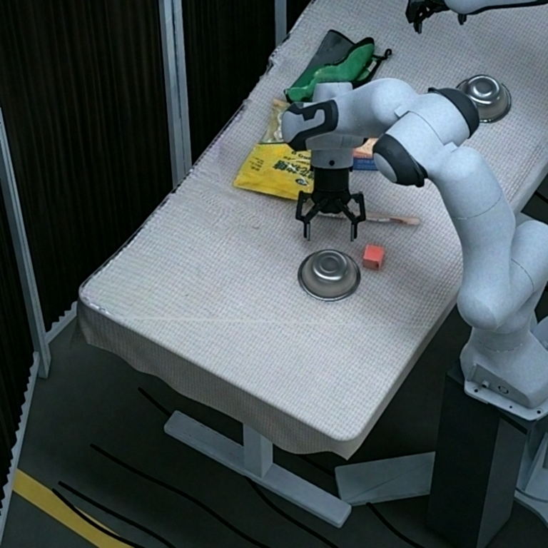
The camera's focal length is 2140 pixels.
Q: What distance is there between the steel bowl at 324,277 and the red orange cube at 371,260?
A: 0.11 m
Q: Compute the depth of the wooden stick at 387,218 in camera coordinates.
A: 4.57 m
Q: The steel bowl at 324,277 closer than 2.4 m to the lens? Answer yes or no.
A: no
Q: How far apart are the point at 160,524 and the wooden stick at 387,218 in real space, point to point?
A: 0.96 m
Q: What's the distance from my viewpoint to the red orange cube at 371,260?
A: 4.49 m
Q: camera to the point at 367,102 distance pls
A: 4.02 m
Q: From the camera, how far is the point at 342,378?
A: 4.37 m
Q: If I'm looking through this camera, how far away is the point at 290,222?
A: 4.58 m
